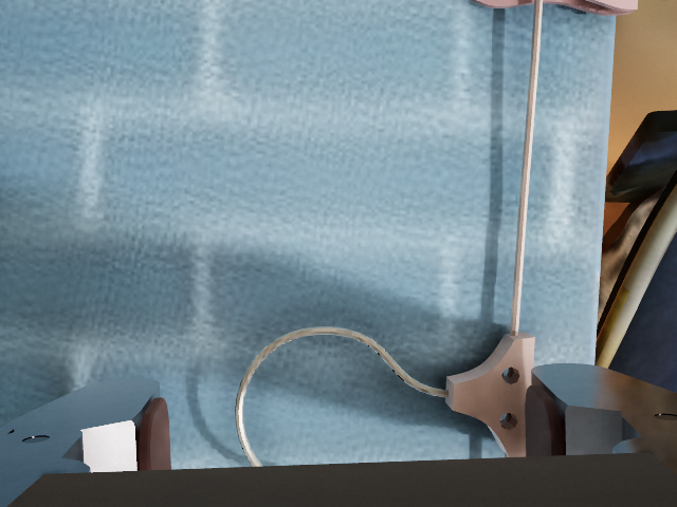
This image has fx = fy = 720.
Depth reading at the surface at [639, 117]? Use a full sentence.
Along the camera's viewing axis, the surface at [639, 117] is 100.6 centimetres out.
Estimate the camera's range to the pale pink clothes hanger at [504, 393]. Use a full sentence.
The photo places the pale pink clothes hanger at [504, 393] at a depth of 21.3 centimetres.
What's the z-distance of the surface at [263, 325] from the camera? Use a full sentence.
The distance from the camera to the surface at [263, 325] is 22.6 centimetres.
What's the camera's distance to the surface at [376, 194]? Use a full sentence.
The estimated depth of the surface at [376, 194] from the camera is 22.4 centimetres.
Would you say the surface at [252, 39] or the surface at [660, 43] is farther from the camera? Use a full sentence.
Of the surface at [252, 39] and the surface at [660, 43], the more distant from the viewpoint is the surface at [660, 43].
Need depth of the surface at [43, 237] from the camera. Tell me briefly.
The surface at [43, 237] sits 22.4 centimetres from the camera.
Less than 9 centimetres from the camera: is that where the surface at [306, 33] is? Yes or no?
No
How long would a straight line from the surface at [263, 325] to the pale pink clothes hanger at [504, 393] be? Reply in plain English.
Straight-line distance, the surface at [263, 325] to the pale pink clothes hanger at [504, 393]: 7.6 centimetres.
